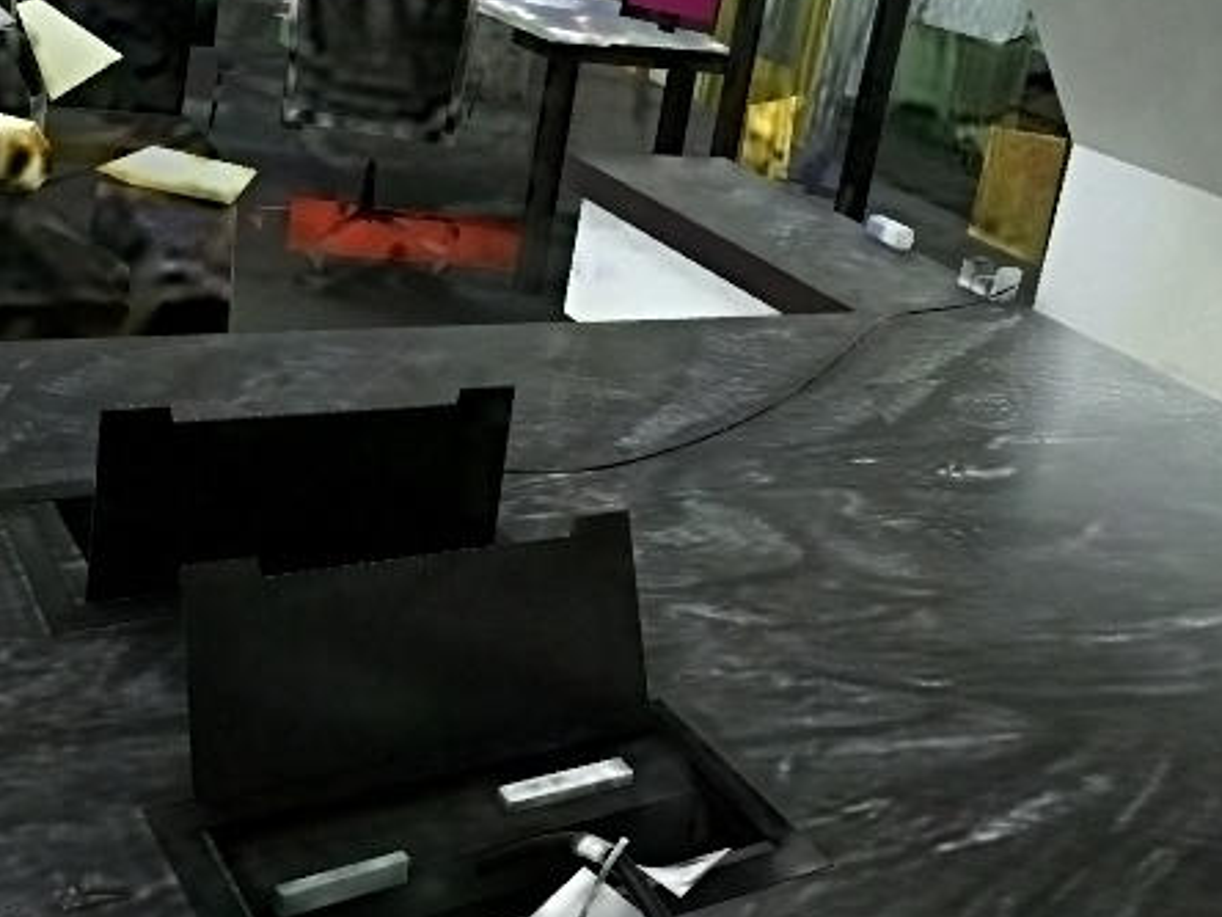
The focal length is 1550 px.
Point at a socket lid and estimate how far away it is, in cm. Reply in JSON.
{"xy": [359, 643], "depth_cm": 61.9}
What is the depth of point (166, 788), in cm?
57.6
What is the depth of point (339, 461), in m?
0.739
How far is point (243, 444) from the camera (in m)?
0.707
